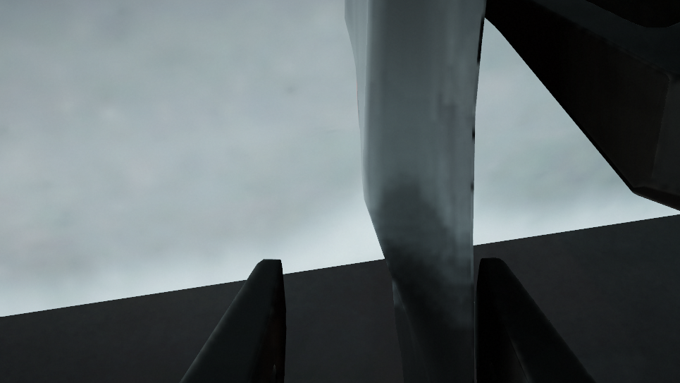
(1) Determine whether the gripper is lined up with the spot at (576, 22) to a tolerance of 1 inch. Yes or no?
Solution: No.
(2) Give the depth of the spot at (652, 42) relative to the camera. (Unit: inches) A rough figure will do.
Solution: 5
(3) Forward distance along the tool axis, fingertips to the spot at (576, 22) in inches? A rough figure will do.
Solution: 1
(4) Say whether the spot at (652, 42) is left of the gripper. Yes or no?
Solution: No.
